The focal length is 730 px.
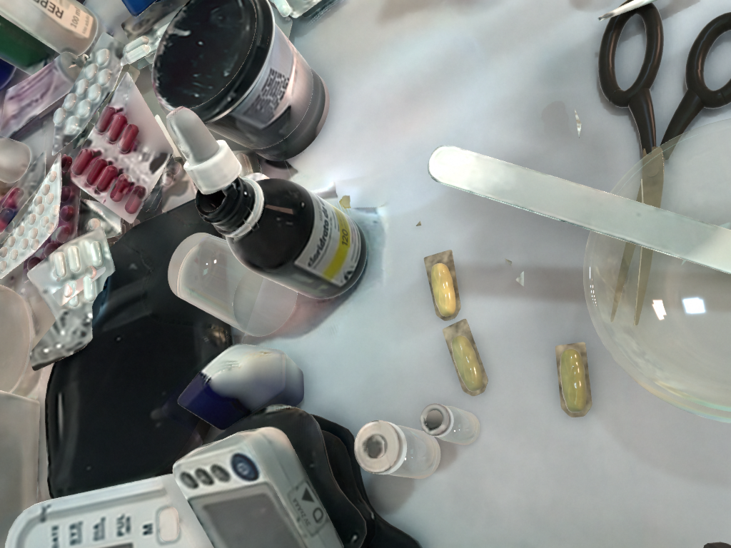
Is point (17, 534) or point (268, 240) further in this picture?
point (17, 534)

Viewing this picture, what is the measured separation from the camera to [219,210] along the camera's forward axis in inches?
13.12

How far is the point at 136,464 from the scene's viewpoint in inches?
16.79

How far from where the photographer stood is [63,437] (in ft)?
1.525

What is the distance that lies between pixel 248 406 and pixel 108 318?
14.6 centimetres

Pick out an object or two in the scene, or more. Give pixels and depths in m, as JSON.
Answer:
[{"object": "small glass vial", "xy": [413, 456], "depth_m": 0.332}, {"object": "white spatula", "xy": [610, 212], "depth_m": 0.298}, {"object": "dark dropper bottle", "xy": [307, 240], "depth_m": 0.361}]

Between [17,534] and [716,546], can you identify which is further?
[17,534]

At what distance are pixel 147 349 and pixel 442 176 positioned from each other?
0.232 m

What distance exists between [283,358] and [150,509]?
107 mm

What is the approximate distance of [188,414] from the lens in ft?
1.377

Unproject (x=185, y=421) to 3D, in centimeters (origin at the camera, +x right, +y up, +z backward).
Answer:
(-10.2, -8.4, -41.9)

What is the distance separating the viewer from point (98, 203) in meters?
0.515

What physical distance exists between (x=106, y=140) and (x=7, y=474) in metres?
0.232

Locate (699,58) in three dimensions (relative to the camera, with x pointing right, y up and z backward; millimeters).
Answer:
(153, 99, -337)

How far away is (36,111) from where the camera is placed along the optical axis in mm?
611

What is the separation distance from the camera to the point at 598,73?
0.363 meters

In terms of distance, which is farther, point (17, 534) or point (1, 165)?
point (1, 165)

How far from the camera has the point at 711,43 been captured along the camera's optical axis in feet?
1.111
